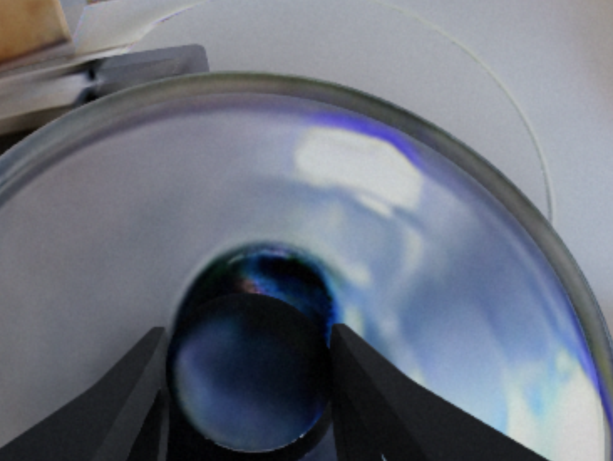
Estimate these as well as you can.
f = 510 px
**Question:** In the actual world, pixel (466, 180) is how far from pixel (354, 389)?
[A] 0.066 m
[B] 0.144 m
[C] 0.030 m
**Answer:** [B] 0.144 m

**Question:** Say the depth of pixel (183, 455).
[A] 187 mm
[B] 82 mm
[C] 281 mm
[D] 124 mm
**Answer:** [D] 124 mm

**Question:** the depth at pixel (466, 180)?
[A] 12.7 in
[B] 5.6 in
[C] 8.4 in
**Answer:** [C] 8.4 in

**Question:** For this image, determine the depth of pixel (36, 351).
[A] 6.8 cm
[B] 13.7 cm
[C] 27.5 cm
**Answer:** [B] 13.7 cm

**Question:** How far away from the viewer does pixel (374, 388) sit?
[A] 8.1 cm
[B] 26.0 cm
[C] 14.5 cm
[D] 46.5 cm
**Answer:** [A] 8.1 cm

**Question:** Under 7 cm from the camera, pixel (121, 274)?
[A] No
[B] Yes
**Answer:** [A] No

